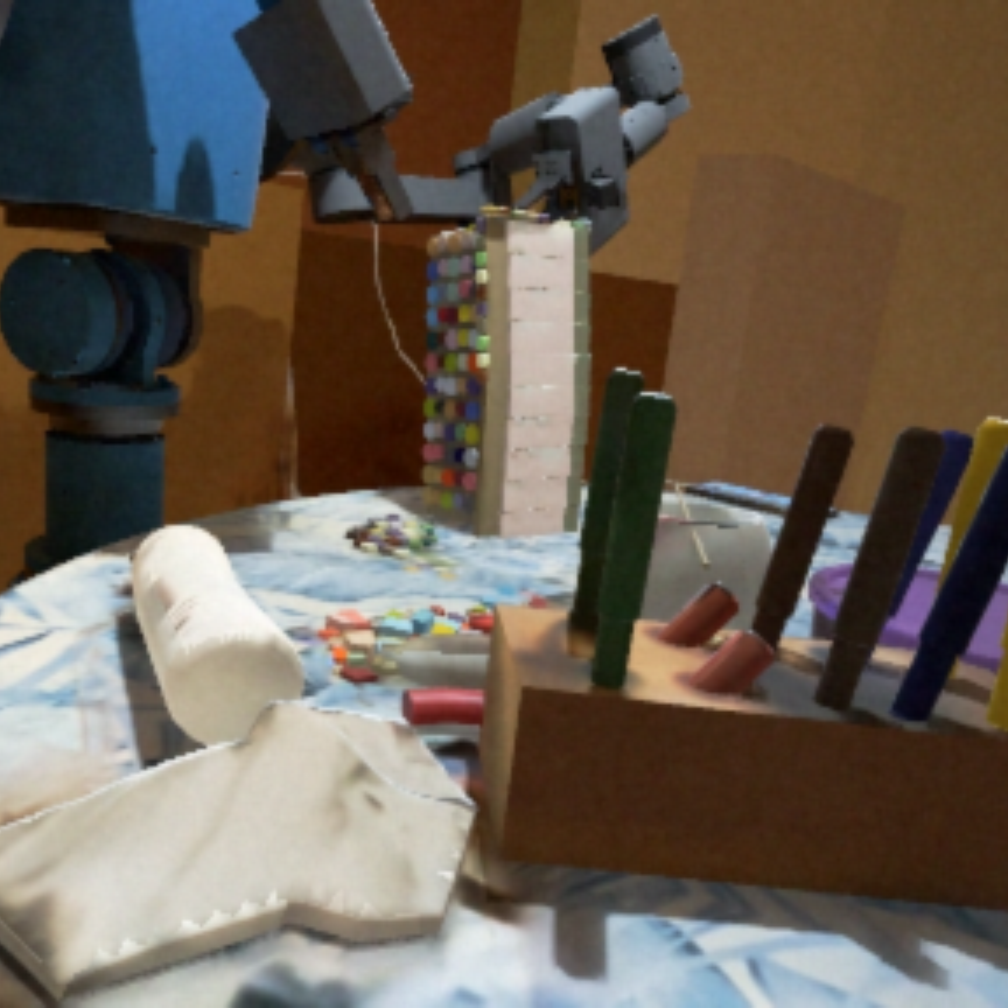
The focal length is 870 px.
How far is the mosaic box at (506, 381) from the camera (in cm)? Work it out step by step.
Physical span ≈ 27.1 cm
Edges: (502, 538), (511, 210)
Span in the image = √((511 − 502)² + (538 − 210)²) = 328 px
Distance from the camera = focal length × physical span ÷ span in the image = 870 × 27.1 ÷ 328 = 71.9 cm
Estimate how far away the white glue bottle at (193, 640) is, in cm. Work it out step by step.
Physical span ≈ 5.1 cm
Edges: (154, 669), (251, 598)
Span in the image = √((251 − 154)² + (669 − 598)²) = 120 px
Distance from the camera = focal length × physical span ÷ span in the image = 870 × 5.1 ÷ 120 = 37.0 cm
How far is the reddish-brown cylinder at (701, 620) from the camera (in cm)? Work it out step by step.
Physical span ≈ 3.1 cm
Edges: (675, 647), (731, 591)
Span in the image = √((731 − 675)² + (647 − 591)²) = 79 px
Distance from the camera = focal length × physical span ÷ span in the image = 870 × 3.1 ÷ 79 = 34.1 cm
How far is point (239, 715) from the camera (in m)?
0.358
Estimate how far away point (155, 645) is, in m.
0.386
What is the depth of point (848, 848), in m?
0.304
